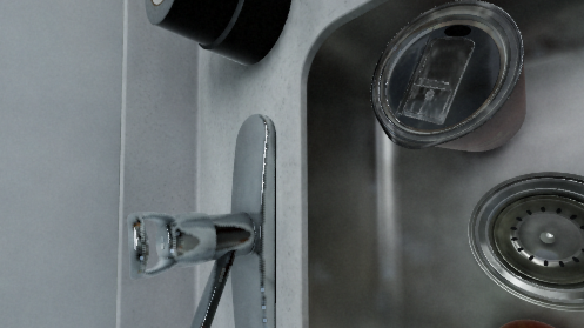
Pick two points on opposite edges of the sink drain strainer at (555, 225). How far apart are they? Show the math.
Real size ≈ 8.2 cm
Edge pixels: (555, 193), (555, 285)
Apparent size = 285 − 193 = 92 px
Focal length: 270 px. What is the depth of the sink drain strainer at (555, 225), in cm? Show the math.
Depth = focal length × real size ÷ apparent size = 270 × 8.2 ÷ 92 = 24.1 cm
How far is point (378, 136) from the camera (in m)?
0.348
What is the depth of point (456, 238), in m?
0.292
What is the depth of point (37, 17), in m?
0.293
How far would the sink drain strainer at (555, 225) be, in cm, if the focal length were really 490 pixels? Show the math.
Depth = focal length × real size ÷ apparent size = 490 × 8.2 ÷ 92 = 43.7 cm
